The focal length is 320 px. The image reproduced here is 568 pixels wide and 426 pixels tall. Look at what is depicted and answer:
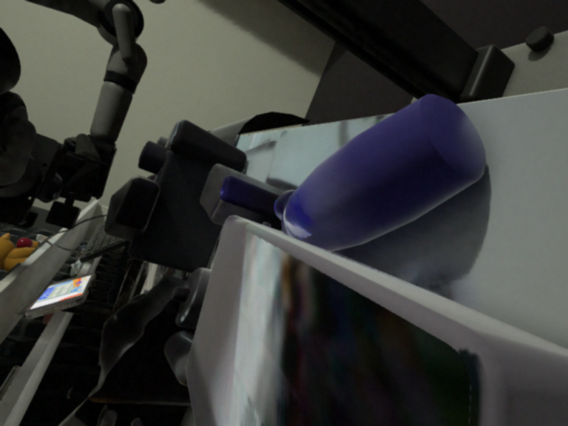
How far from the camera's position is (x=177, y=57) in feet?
6.00

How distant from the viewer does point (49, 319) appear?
22.91 inches

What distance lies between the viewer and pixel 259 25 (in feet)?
6.44

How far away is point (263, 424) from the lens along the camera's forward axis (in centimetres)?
4.9

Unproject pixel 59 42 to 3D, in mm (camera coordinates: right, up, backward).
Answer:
(-1141, 867, -1617)

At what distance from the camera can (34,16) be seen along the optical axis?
5.127ft

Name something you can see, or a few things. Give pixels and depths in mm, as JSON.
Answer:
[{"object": "phone playing cartoon", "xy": [63, 291], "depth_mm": 541}, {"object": "blue tapered cylinder", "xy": [359, 191], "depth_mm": 73}]

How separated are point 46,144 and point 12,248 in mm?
676

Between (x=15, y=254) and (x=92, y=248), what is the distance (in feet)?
0.64

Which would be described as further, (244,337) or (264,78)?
(264,78)

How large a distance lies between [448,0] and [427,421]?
165.4 centimetres

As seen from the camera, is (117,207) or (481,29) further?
(481,29)

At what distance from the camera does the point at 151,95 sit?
1814 mm

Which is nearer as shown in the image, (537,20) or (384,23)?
(384,23)

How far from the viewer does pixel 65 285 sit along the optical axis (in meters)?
0.57

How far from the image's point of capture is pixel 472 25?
1.11 meters

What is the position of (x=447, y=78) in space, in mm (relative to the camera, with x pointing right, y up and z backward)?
(345, 286, -673)

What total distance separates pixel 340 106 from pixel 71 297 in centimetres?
161.1
